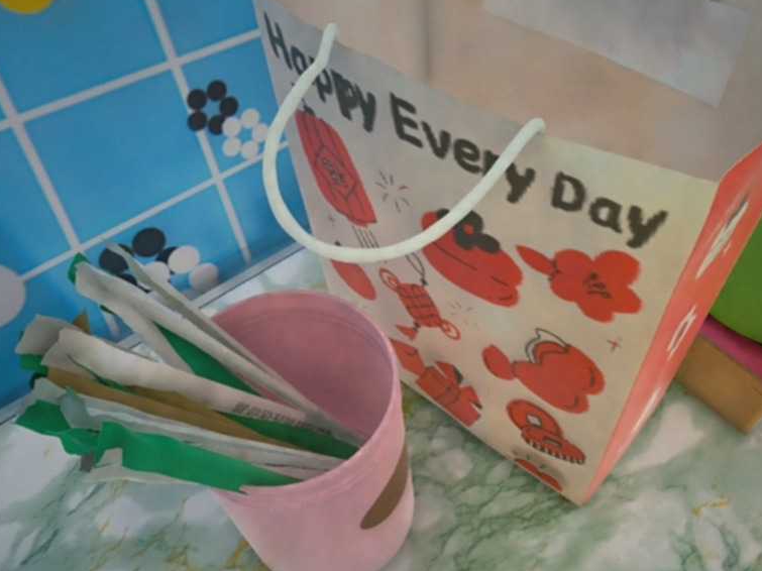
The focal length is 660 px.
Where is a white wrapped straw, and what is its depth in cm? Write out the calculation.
Position in the image: (136, 322)
Endpoints: (75, 273), (188, 366)
Apparent size = sqrt((188 - 75)**2 + (366 - 273)**2) = 146 px
Real size ~ 6.3 cm
Distance = focal length * real size / apparent size = 660 * 6.3 / 146 = 28.5 cm
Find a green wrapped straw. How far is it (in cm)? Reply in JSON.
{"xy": [240, 471], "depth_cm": 26.4}
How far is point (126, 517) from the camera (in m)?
0.423
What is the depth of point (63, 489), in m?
0.433
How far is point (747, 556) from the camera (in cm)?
40.3
